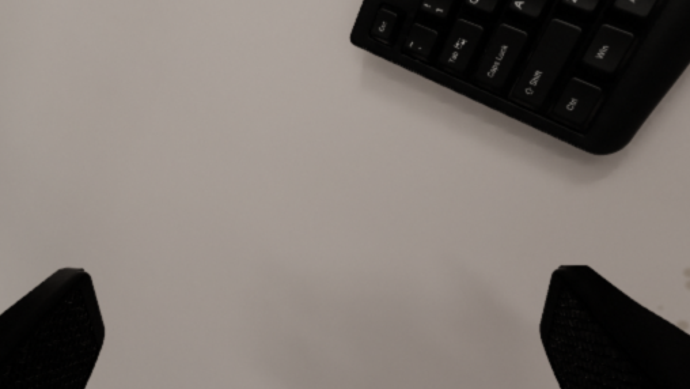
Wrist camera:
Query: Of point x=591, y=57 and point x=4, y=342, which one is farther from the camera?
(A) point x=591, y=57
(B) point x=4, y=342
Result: A
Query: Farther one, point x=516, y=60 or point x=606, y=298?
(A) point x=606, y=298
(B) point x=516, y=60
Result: B
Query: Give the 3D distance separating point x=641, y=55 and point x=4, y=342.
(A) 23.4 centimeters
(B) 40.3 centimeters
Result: A
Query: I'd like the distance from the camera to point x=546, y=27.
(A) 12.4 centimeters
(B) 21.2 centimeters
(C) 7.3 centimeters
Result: B
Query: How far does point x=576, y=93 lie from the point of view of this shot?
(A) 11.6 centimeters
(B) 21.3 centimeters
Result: B
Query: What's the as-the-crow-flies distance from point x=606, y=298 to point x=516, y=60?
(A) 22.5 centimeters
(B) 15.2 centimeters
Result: B
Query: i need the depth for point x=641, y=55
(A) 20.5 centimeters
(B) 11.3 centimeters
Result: A
